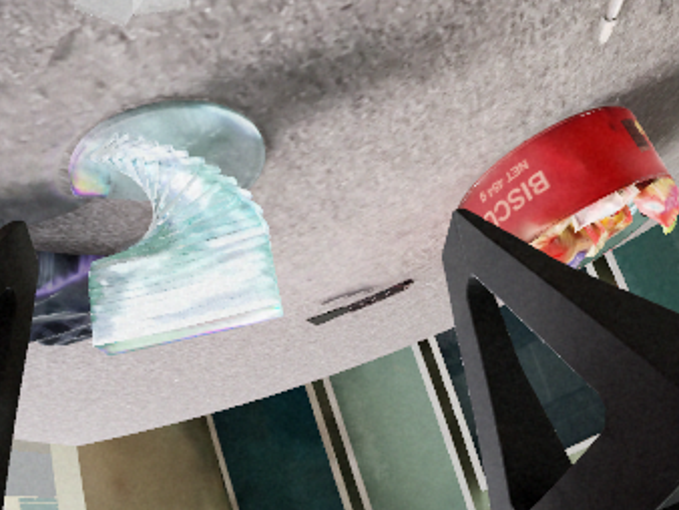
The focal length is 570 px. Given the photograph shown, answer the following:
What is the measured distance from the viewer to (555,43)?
398 millimetres

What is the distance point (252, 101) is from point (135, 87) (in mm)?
77

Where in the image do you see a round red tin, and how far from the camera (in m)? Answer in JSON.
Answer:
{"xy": [505, 193], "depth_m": 0.532}

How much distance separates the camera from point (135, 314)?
1.081ft

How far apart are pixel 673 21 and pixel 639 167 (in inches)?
5.41

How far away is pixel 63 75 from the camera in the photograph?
27.5 cm

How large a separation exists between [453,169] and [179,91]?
11.33 inches

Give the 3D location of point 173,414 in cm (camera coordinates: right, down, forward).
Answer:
(-33.8, 35.2, 116.0)

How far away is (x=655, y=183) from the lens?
51.6 cm

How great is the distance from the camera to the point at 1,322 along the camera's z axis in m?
0.10

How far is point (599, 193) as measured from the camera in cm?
48.2

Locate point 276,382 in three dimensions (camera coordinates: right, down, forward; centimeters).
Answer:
(-11.7, 25.2, 110.5)

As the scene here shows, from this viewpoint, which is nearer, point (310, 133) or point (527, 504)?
point (527, 504)

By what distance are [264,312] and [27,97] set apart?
18.9 centimetres

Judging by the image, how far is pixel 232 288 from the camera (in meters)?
0.34

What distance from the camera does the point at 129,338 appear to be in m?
0.33
